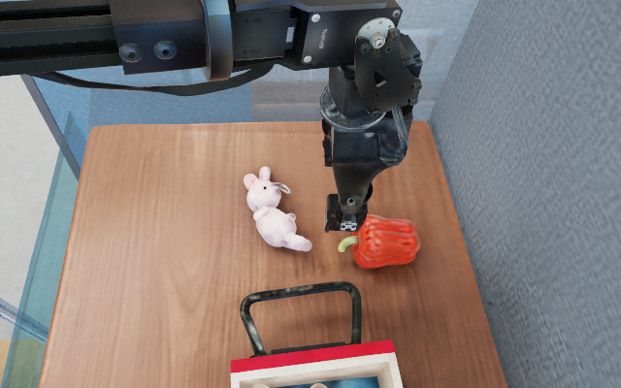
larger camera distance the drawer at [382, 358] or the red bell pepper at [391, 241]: red bell pepper
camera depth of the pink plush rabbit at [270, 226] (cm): 42.5
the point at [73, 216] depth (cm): 44.9
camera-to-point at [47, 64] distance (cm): 17.7
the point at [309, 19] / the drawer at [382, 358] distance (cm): 23.0
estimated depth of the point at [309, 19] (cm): 19.3
